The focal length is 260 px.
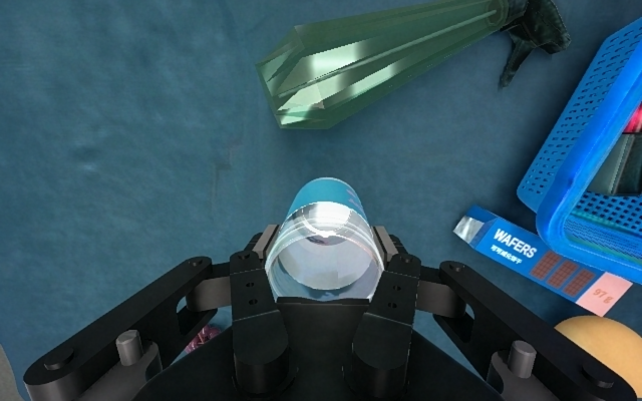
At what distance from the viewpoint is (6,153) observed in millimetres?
328

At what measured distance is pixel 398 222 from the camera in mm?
346

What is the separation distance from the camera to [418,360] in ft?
0.21

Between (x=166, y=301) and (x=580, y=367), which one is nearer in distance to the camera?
(x=580, y=367)

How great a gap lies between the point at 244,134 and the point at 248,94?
0.05 meters

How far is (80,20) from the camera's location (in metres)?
0.28

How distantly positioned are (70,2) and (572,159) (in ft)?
1.73

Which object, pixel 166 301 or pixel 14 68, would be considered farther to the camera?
pixel 14 68

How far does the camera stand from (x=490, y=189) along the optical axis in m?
0.33

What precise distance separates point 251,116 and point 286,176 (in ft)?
0.27

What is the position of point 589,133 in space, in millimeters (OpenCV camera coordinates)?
(228, -57, 220)

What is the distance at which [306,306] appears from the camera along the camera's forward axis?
3.24 inches

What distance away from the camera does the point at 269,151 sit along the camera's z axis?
0.32 meters

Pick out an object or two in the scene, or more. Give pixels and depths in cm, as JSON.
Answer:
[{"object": "green spray bottle", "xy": [307, 66], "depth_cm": 22.5}, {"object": "blue basket", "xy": [572, 170], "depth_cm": 22.4}]

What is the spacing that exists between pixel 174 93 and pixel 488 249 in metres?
0.41

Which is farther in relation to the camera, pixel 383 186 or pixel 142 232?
pixel 142 232

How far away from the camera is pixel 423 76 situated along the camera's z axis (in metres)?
0.30

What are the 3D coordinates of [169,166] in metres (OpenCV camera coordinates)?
(-0.193, -0.043, 0.330)
